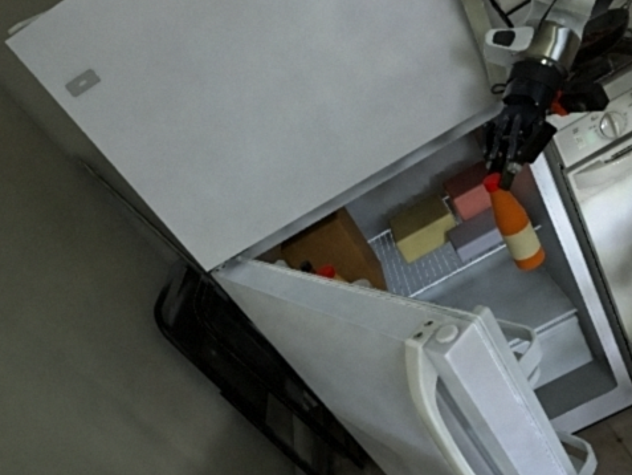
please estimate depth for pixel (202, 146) 1020 millimeters.
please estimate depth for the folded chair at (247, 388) 1775 millimeters.
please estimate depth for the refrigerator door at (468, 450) 691 millimeters.
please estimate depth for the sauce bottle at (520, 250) 797 millimeters.
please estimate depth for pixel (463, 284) 1806 millimeters.
